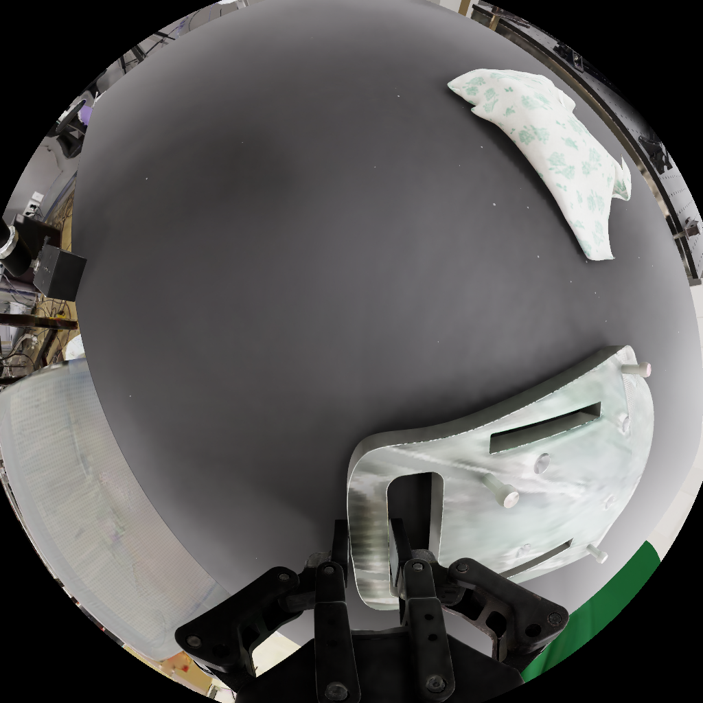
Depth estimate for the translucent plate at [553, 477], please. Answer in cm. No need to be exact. Approximately 11 cm.
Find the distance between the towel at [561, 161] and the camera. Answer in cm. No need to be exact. I'd say 10 cm.
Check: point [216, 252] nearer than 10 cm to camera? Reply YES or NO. NO
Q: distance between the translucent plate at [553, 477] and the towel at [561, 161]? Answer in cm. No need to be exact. About 21 cm apart.
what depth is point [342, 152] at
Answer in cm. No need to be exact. Estimated at 14 cm.
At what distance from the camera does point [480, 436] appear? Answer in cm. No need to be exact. 11 cm or so.
